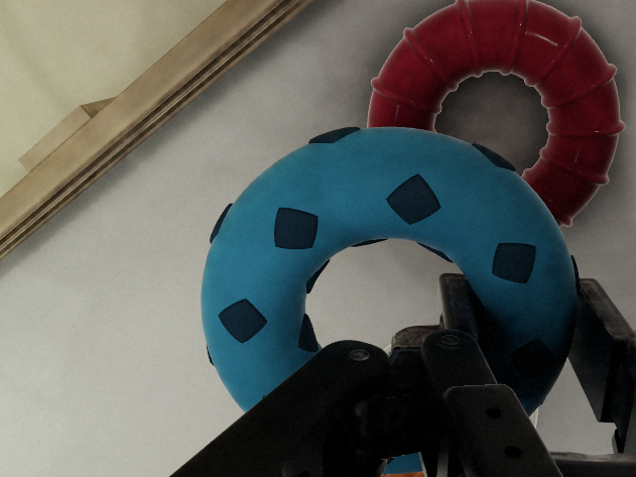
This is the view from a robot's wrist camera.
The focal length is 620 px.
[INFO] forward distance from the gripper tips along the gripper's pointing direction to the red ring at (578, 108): 68 mm
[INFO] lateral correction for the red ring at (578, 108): right
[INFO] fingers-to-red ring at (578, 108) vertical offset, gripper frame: 43 mm up
